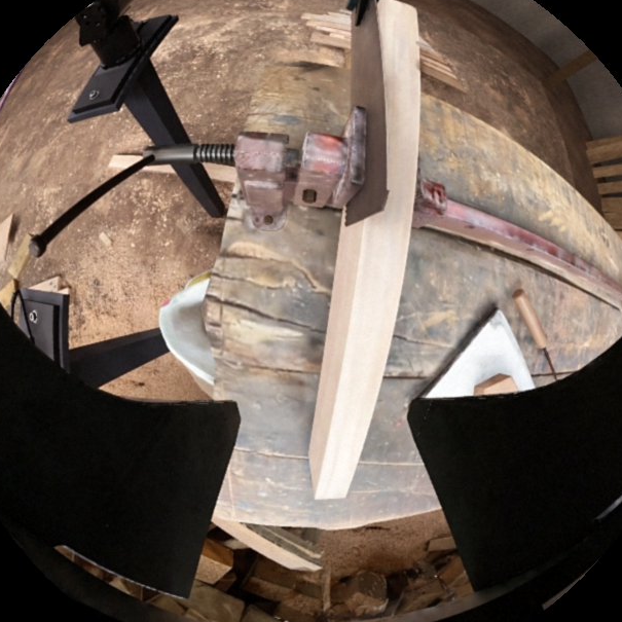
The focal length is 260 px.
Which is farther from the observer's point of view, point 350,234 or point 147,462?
point 350,234

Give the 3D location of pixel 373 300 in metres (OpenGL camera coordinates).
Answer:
(0.036, 0.006, -0.146)

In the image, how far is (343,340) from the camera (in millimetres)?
157

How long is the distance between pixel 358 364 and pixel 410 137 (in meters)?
0.141

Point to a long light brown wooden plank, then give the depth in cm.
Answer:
(360, 286), 14.3 cm

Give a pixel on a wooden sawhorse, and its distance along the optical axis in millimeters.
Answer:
(317,554), 424 millimeters

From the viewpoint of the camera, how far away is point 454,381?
0.257 m

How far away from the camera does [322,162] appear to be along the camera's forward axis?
139 mm

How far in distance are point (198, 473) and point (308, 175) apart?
0.539 ft

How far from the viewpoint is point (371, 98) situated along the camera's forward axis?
0.118 metres

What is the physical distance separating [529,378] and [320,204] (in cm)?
37.6

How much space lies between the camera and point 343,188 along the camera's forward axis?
0.142 metres

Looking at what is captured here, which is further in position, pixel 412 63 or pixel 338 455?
pixel 338 455

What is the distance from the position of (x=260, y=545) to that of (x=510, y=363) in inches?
25.51

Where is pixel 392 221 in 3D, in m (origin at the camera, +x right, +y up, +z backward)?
(0.045, 0.050, -0.134)

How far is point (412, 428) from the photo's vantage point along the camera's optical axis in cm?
9.5

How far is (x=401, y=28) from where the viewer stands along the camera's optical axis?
3.73 inches

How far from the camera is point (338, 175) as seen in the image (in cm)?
14.7

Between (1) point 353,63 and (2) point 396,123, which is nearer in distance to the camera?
(2) point 396,123
